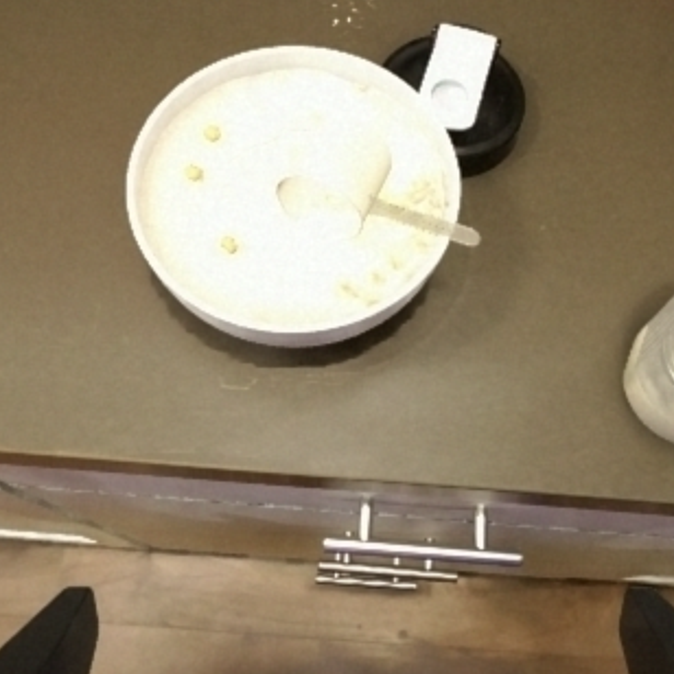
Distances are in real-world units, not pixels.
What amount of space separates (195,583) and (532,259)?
99.2cm

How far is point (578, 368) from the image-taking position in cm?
42.0

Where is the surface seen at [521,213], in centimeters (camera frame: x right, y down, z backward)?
(11.1, -7.5, -45.1)

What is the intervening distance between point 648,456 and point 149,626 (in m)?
1.029

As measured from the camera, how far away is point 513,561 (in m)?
0.501

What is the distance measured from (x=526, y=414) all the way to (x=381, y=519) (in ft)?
0.799

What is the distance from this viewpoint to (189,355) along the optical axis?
41.6cm

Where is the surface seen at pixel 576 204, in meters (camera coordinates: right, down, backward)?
(0.145, -0.081, -0.454)

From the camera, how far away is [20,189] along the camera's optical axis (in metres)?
0.446

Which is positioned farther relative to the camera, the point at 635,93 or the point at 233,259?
the point at 635,93

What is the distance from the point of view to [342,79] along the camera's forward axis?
16.39 inches

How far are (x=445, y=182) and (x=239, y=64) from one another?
0.419 feet

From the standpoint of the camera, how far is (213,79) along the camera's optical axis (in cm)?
40.2

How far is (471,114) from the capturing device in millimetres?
416

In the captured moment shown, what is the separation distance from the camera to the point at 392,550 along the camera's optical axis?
500 millimetres

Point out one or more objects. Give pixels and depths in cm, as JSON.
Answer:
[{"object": "white bowl", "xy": [353, 68], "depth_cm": 40.6}, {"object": "powder", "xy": [300, 99], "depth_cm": 40.8}, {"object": "drawer", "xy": [136, 508], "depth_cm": 67.8}, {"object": "white plastic scoop", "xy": [342, 147], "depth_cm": 36.2}]
